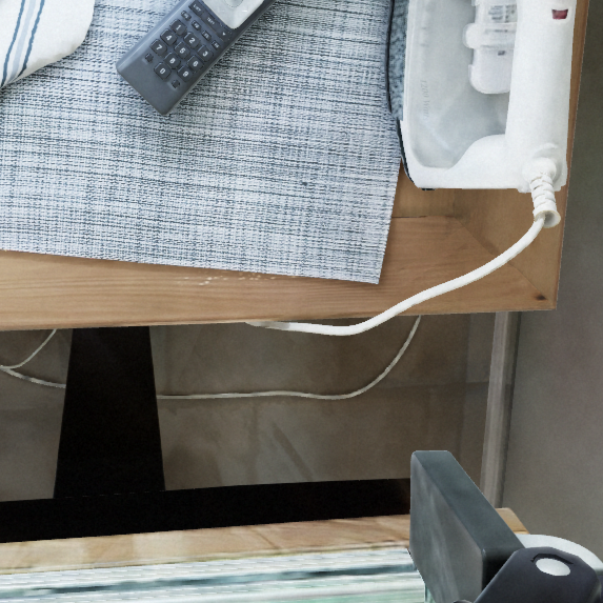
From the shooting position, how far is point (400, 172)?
64.4 cm

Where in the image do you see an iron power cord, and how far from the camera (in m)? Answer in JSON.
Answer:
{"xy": [429, 292], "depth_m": 0.545}

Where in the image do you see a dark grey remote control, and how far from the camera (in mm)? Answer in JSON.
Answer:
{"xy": [220, 16], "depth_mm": 540}

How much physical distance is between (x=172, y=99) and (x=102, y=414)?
36.7 cm

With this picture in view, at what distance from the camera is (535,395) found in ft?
4.45

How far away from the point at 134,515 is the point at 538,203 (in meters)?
0.38

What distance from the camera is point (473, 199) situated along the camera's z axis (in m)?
0.66

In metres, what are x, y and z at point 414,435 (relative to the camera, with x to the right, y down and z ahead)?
(0.179, 0.214, 1.488)

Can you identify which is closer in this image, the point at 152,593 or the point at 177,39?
the point at 177,39

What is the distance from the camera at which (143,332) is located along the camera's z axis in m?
0.98

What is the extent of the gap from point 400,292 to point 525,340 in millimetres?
737

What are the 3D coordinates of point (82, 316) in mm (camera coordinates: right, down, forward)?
(-169, 12, 632)

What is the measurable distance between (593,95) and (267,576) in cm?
79.1

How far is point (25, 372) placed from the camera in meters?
1.30

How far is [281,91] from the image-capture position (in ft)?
1.96

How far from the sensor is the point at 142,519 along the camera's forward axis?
659 millimetres

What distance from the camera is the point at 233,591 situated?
593 mm
